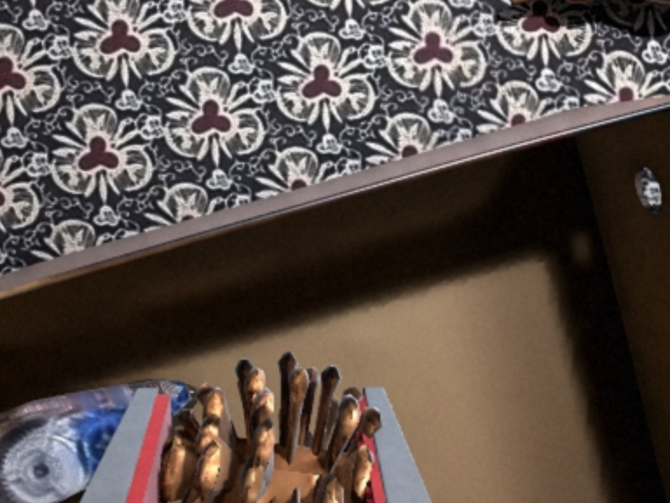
Estimate depth: the pine cone at (208,482). Answer in cm.
=> 15
What's the distance to pixel (374,201) from the camera position? Answer in cm.
=> 34
Depth of pixel (616,379) from the viewer? Answer in cm.
=> 36
Does pixel (128,446) or pixel (170,254) sit farther from the camera?
=> pixel (170,254)
Tell me how far into the scene pixel (644,369) sits, measured from the camera. Answer in cm.
=> 35
